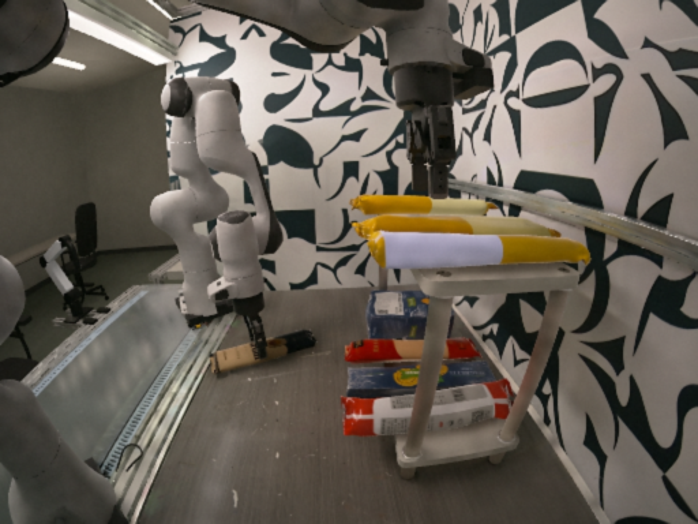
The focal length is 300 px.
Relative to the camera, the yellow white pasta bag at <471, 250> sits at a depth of 289 millimeters.
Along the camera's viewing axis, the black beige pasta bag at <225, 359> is 653 millimeters out.
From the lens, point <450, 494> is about 350 millimeters away.
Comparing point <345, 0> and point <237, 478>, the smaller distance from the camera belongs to point <345, 0>.
